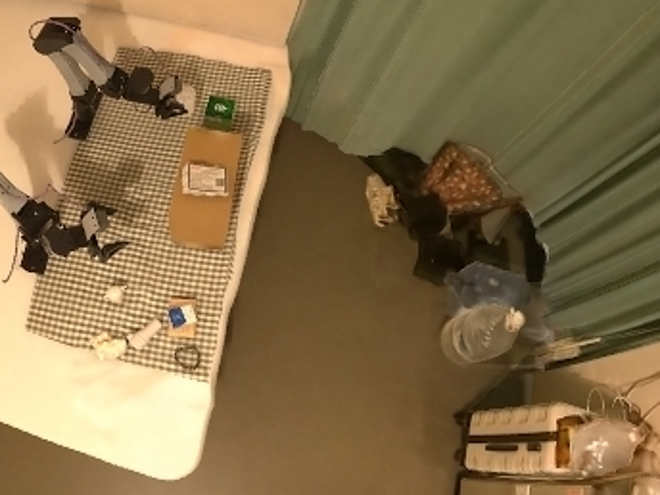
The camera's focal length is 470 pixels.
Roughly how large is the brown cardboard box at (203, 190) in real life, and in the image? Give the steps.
Physical size ≈ 33.9 cm
Endpoints: (194, 247), (213, 130)
Size in pixels = √((213 - 194)² + (247 - 130)²) = 119 px
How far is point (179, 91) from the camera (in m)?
1.290
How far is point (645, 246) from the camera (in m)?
1.850
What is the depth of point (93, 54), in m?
1.111
